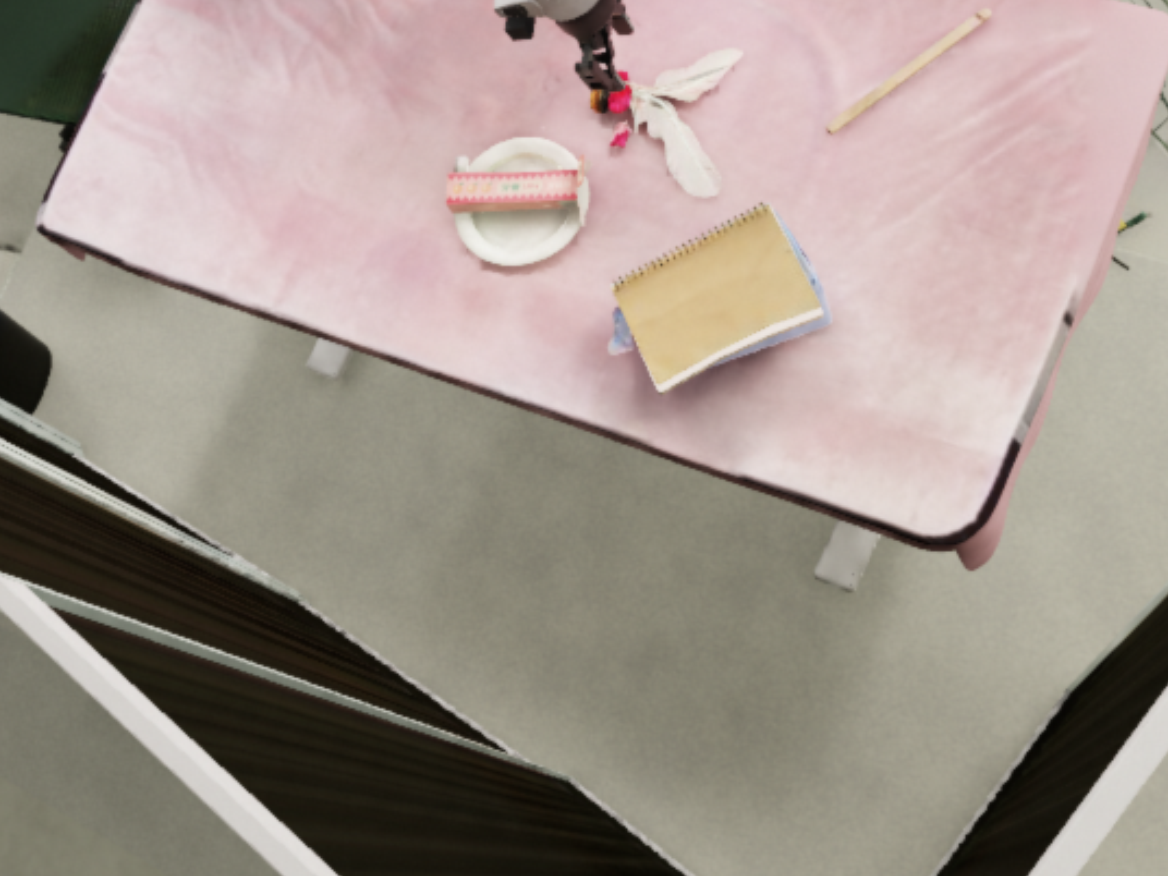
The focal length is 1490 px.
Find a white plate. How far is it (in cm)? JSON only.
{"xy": [548, 225], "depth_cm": 192.4}
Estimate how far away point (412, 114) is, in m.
2.023
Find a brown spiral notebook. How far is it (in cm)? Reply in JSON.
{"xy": [733, 266], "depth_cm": 173.2}
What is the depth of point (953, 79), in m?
1.810
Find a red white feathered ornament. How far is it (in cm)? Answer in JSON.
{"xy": [667, 127], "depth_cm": 189.1}
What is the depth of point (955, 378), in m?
1.729
